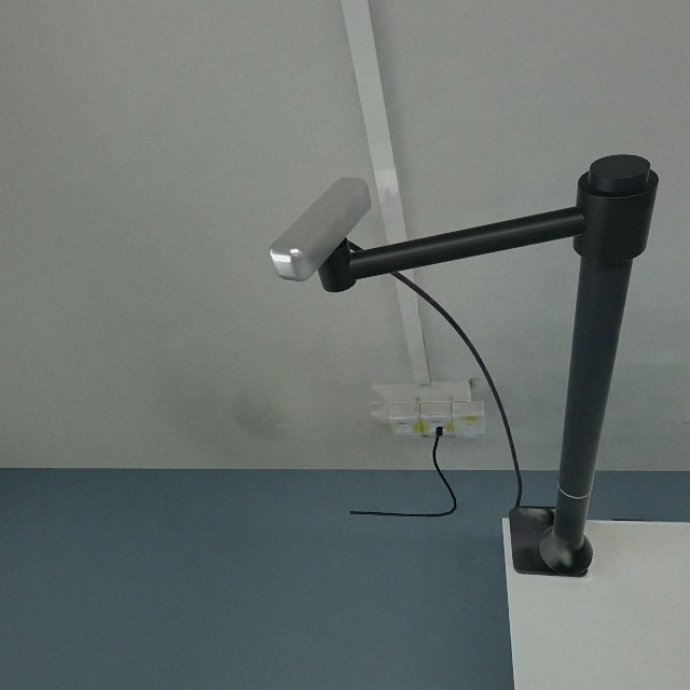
The distance between the lens and the surface at (606,628) is 537 millimeters.
Measured in 3D, the distance from the surface at (242,501) to the surface at (286,301) is 790 millimeters.
From the viewpoint of this photo, the surface at (375,133) is 879 millimeters away.
The surface at (286,301) appears at a camera distance of 1202 millimeters.
With the surface at (91,98) set to zero depth, the surface at (419,587) sits at 401 millimeters.
As the crow flies, the surface at (91,98) to the surface at (515,100) is 755 millimeters.
